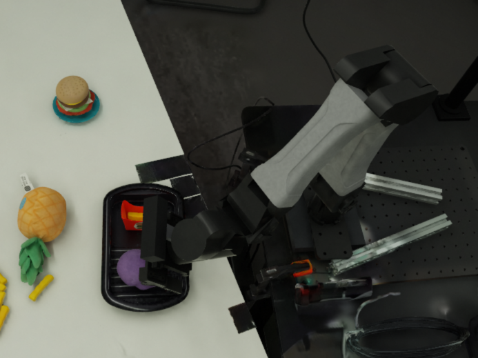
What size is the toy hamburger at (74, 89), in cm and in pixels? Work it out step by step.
Physical size ≈ 6.5 cm
Edge pixels: (55, 89), (88, 89)
Size in the image = 88 − 55 = 33 px
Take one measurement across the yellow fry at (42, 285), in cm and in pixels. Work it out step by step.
Physical size ≈ 5.3 cm
Edge pixels: (31, 299), (51, 275)
Size in the image = √((51 − 31)² + (299 − 275)²) = 31 px
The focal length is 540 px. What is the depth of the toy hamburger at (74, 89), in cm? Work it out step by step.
Distance = focal length × physical size / size in the image = 540 × 6.5 / 33 = 106.4 cm
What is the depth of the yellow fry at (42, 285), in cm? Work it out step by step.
Distance = focal length × physical size / size in the image = 540 × 5.3 / 31 = 92.3 cm
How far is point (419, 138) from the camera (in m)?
1.219
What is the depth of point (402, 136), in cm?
121.6
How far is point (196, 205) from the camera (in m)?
1.075
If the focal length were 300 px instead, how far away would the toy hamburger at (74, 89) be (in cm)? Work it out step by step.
Distance = focal length × physical size / size in the image = 300 × 6.5 / 33 = 59.1 cm
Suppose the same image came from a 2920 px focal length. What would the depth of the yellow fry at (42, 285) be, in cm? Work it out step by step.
Distance = focal length × physical size / size in the image = 2920 × 5.3 / 31 = 499.2 cm
